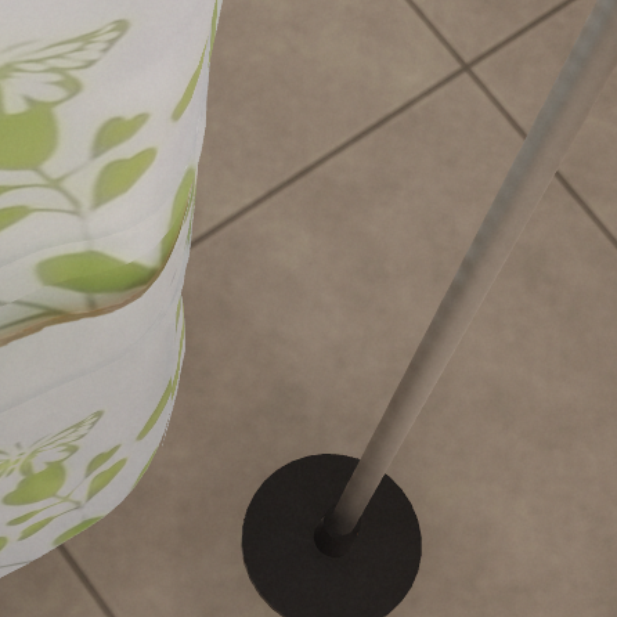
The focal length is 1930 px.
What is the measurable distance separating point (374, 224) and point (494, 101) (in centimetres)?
18.4

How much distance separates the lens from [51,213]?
88.3 cm

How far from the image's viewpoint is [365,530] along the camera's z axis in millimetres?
1701

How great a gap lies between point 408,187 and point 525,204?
32.81 inches

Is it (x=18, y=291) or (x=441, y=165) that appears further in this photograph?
(x=441, y=165)

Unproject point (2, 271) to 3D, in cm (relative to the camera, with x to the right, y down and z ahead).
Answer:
(-14.5, -1.7, 90.9)

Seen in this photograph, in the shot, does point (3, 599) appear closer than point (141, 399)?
No

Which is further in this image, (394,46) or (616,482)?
(394,46)

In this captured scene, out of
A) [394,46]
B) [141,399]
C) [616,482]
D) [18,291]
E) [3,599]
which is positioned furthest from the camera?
[394,46]

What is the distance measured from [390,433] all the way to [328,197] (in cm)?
49.0

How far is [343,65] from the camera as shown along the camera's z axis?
1.890 meters

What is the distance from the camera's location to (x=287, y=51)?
6.192 feet

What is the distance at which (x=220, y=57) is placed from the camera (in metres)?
1.876

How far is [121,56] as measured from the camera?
76.6 centimetres

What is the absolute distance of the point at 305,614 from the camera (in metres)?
1.675

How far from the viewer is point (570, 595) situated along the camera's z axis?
1.722 metres

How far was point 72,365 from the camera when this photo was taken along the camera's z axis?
3.477 feet

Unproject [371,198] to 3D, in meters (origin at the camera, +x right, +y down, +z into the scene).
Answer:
(0.060, -0.105, 1.840)

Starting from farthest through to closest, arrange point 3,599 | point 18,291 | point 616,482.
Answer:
point 616,482 > point 3,599 > point 18,291

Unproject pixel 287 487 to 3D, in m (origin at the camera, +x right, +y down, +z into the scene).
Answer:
(-0.019, 0.159, 1.713)

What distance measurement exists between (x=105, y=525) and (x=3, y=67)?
39.13 inches

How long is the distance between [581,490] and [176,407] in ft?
1.229

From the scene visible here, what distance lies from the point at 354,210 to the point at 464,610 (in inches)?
15.41
